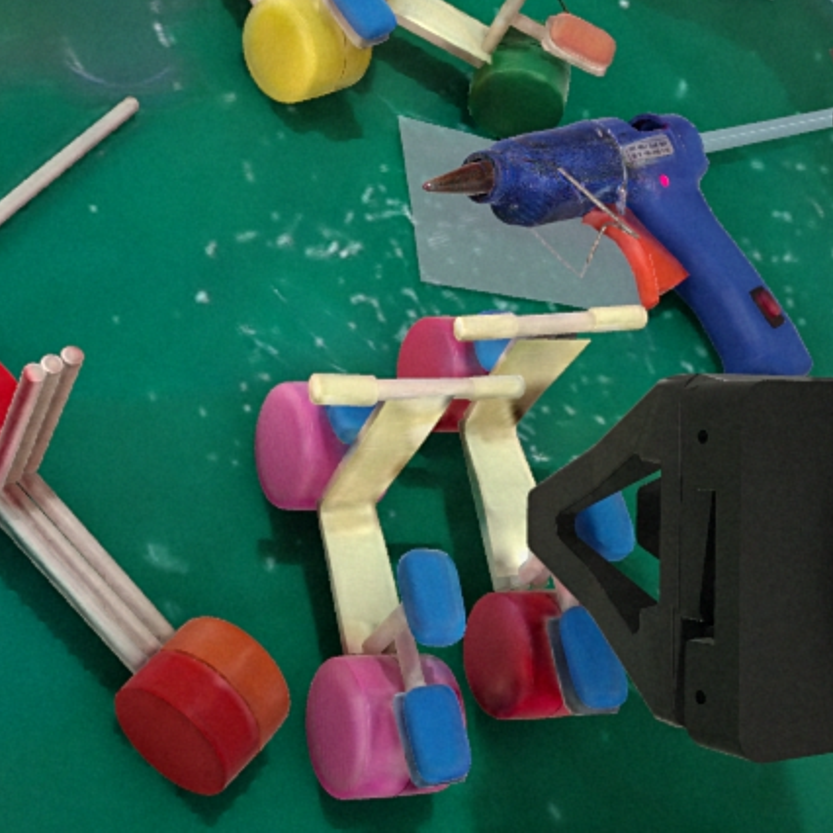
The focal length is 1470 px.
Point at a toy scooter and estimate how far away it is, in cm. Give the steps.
Pixel: (360, 438)
Edges: (386, 797), (390, 379)
Size in the image = √((390 − 386)² + (797 − 379)²) = 418 px
Real size ≈ 9.6 cm
Depth = focal length × real size / size in the image = 1470 × 9.6 / 418 = 33.8 cm
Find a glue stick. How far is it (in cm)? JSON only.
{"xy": [789, 124], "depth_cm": 56.6}
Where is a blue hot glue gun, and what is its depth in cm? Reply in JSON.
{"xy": [736, 307], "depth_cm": 48.3}
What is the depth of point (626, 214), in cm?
48.5
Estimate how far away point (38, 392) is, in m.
0.291
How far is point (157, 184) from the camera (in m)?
0.418
